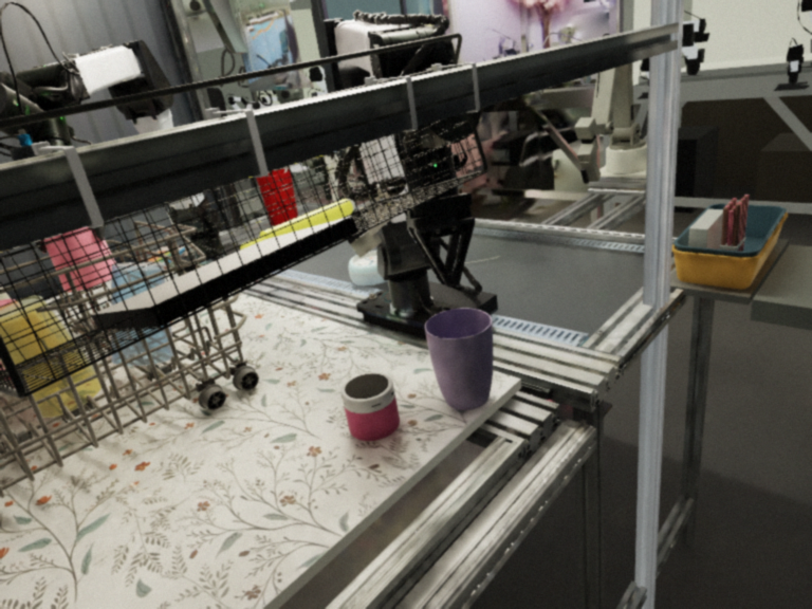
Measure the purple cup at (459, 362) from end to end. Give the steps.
Physical size: about 12.1 cm
Edges: (457, 308), (461, 410)
Size in the image = sqrt((461 - 457)^2 + (410 - 308)^2) = 102 px
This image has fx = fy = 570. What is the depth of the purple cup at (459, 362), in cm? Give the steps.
Distance = focal length * physical size / size in the image = 570 * 12.1 / 102 = 67.6 cm
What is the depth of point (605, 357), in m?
0.738
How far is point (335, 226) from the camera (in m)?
0.362
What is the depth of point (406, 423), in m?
0.668
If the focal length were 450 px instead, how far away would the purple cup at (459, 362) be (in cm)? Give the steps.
Distance = focal length * physical size / size in the image = 450 * 12.1 / 102 = 53.4 cm
